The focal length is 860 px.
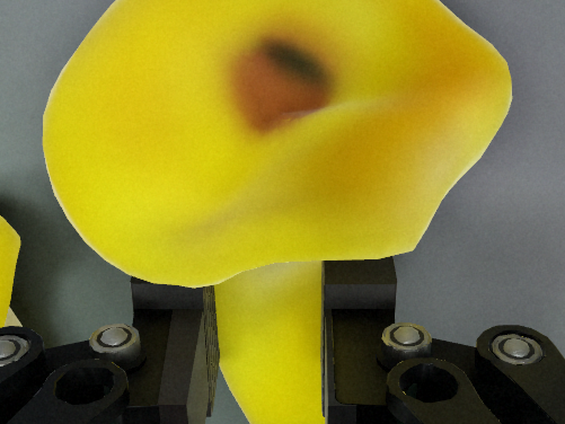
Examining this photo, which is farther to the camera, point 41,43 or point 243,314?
point 41,43

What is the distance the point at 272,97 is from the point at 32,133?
5.9cm

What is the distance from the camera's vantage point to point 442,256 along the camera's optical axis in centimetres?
13.8

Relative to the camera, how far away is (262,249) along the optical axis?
0.075m

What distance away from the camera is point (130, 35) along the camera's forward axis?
0.280 ft

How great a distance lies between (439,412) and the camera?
0.238ft

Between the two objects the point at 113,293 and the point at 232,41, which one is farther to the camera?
the point at 113,293

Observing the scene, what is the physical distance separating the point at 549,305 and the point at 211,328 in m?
0.067

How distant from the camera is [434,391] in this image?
0.268 feet

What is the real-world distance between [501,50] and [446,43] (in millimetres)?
39

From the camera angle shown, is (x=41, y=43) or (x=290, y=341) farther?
(x=41, y=43)

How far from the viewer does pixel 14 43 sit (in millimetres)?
129

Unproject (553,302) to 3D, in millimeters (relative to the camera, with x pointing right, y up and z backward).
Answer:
(44, -15, -140)

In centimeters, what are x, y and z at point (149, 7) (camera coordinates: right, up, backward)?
(-1.3, 2.1, -8.8)

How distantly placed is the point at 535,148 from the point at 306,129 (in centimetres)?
5.8

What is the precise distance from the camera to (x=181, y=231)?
3.13 inches

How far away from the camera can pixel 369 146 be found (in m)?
0.076

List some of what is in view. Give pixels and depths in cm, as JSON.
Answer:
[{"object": "yellow mushroom", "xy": [291, 60], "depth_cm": 8.9}]
